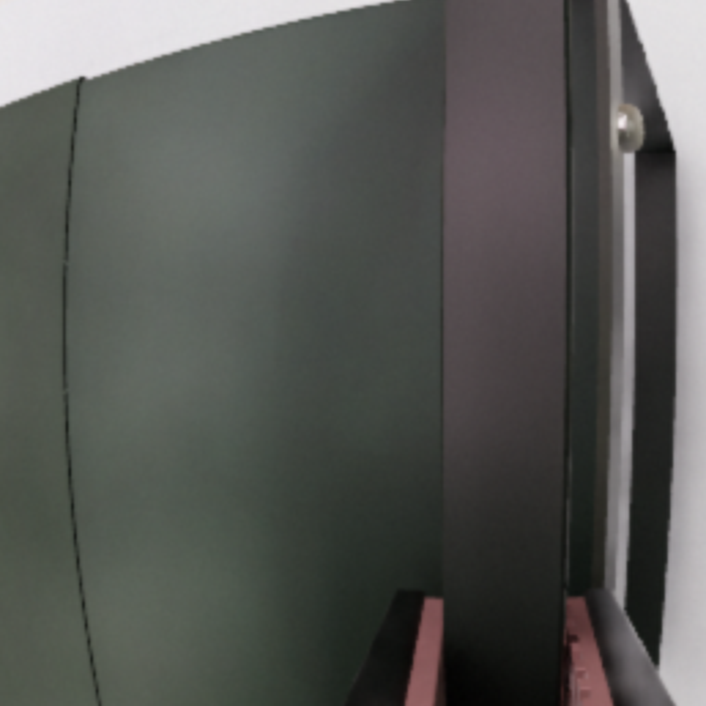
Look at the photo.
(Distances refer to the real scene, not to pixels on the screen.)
how far is it point (310, 329) to point (403, 600)
Tell me briefly. It comes to 57 millimeters.
How far apart are point (212, 638) and point (378, 99) in real space, point to point? Tell me briefly. Close to 113 millimeters.
I need to know if point (212, 638) is closer than 100 millimeters to the camera. No.
Tell me the distance between point (636, 365) and point (365, 622). Tell me briefly. About 151 millimeters.
